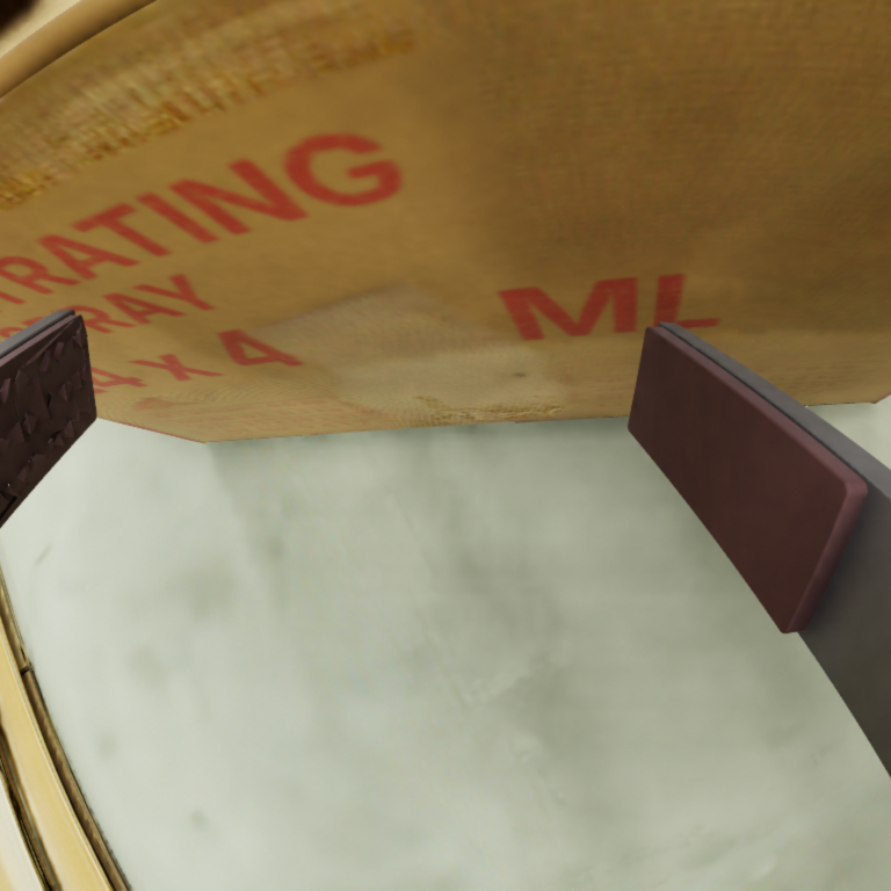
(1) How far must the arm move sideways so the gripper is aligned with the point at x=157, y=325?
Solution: Maybe 0.044 meters to the left.
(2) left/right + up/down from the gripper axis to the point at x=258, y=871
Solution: Shift 0.053 meters to the left and 0.265 meters down.
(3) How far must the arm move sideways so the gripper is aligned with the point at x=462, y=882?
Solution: Maybe 0.041 meters to the right.
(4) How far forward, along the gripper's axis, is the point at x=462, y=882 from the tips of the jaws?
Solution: 0.012 meters along the approach axis.
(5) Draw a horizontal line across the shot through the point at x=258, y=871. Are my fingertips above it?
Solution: Yes.
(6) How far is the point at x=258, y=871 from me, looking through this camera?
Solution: Depth: 0.246 meters.
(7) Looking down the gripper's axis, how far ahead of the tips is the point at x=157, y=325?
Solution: About 0.028 meters along the axis.
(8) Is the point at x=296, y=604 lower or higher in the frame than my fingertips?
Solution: The point at x=296, y=604 is lower in the frame.
